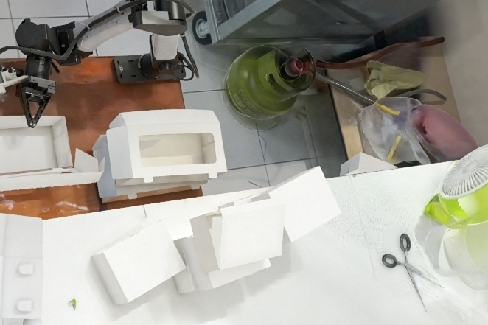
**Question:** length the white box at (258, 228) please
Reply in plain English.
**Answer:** The true length of the white box at (258, 228), not its pixel size, is 0.19 metres.

